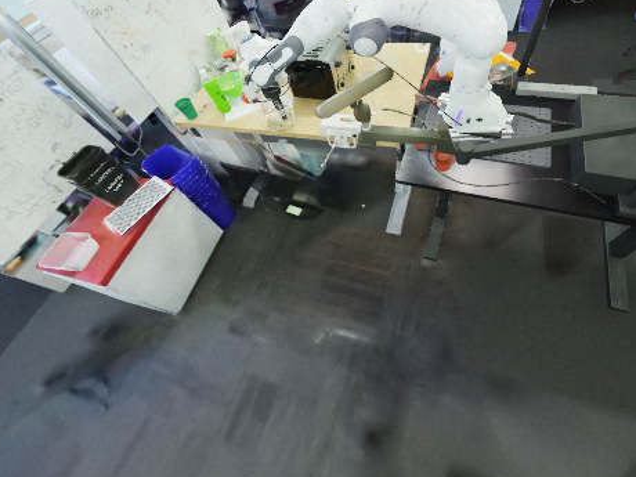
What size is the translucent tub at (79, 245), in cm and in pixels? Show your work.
Physical span ≈ 19.1 cm
Edges: (58, 269), (85, 233)
Span in pixels = √((85 - 58)² + (269 - 233)²) = 45 px
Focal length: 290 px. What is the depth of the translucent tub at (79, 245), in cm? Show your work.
Depth = focal length · physical span / span in pixels = 290 · 19.1 / 45 = 123.1 cm
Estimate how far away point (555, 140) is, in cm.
59.1
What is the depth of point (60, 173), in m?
1.266
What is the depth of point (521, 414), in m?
1.205
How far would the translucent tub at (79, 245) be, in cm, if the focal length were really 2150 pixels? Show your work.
Depth = focal length · physical span / span in pixels = 2150 · 19.1 / 45 = 912.6 cm
